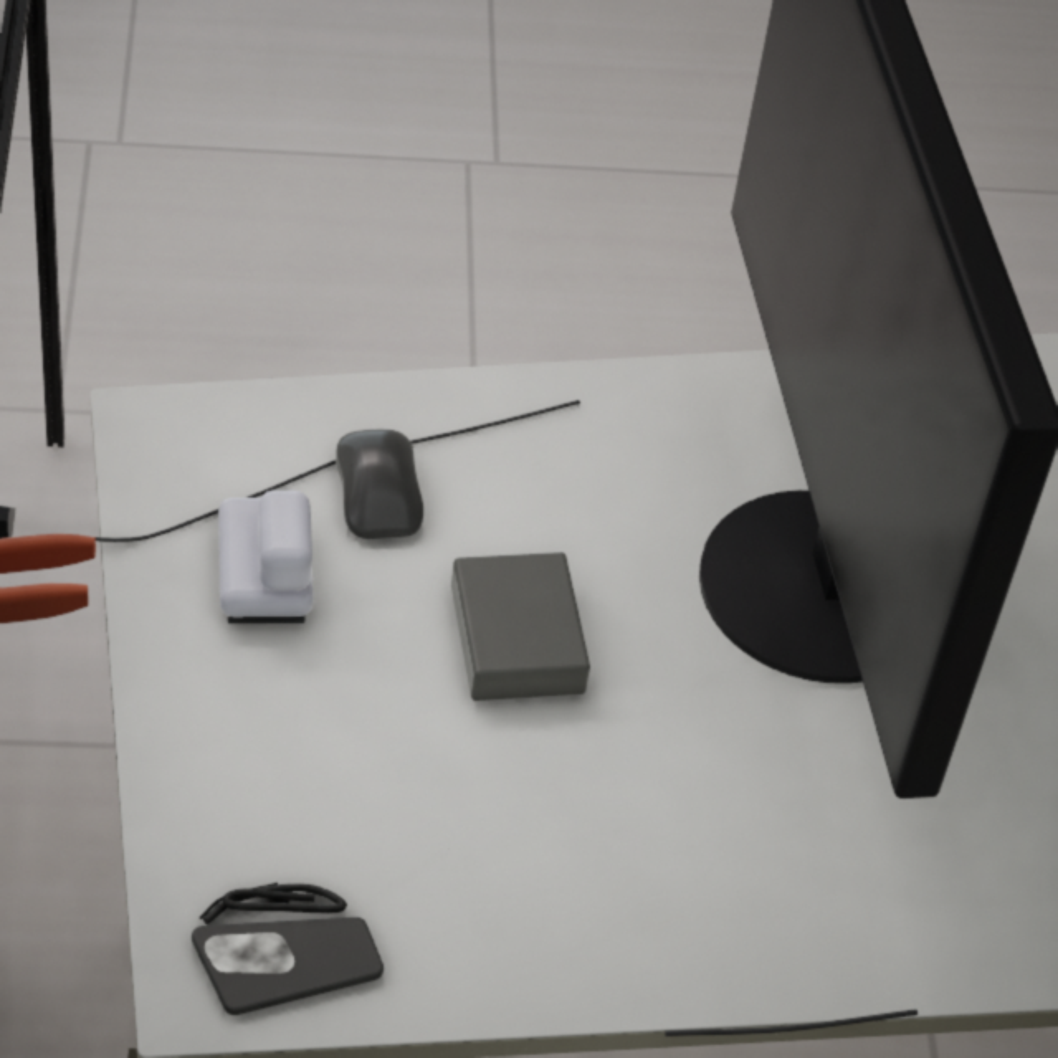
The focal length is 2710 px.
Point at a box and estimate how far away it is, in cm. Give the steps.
Position in the image: (531, 600)
Opposite edges: (459, 635), (578, 616)
Size in pixels = sqrt((578 - 459)**2 + (635 - 616)**2) = 121 px
Real size ~ 9.3 cm
Depth = focal length * real size / size in pixels = 2710 * 9.3 / 121 = 208.3 cm
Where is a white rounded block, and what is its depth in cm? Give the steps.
Position in the image: (250, 526)
Opposite edges: (263, 494), (267, 622)
Size in pixels = sqrt((267 - 263)**2 + (622 - 494)**2) = 128 px
Real size ~ 10.0 cm
Depth = focal length * real size / size in pixels = 2710 * 10.0 / 128 = 211.7 cm
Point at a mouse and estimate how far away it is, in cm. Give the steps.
Position in the image: (394, 509)
Opposite edges: (342, 489), (416, 478)
Size in pixels = sqrt((416 - 342)**2 + (489 - 478)**2) = 75 px
Real size ~ 6.0 cm
Depth = focal length * real size / size in pixels = 2710 * 6.0 / 75 = 216.8 cm
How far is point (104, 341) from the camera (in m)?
3.32
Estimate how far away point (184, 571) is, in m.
2.13
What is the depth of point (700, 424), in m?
2.30
